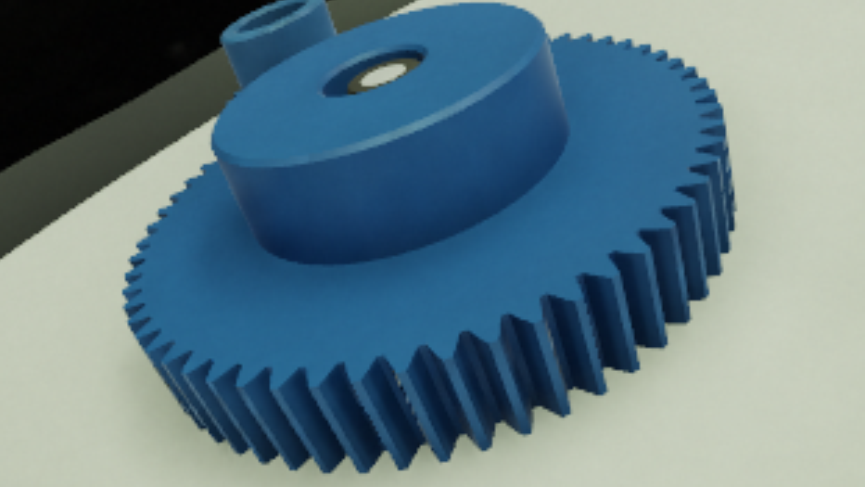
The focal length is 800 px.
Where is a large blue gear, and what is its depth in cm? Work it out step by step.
Pixel: (321, 229)
Opposite edges: (143, 350), (722, 118)
Apparent size = sqrt((722 - 143)**2 + (350 - 118)**2) = 624 px
Actual size ~ 5.4 cm
Depth = focal length * actual size / apparent size = 800 * 5.4 / 624 = 6.9 cm
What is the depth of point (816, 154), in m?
0.077
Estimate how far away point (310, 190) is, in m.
0.062
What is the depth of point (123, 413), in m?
0.073
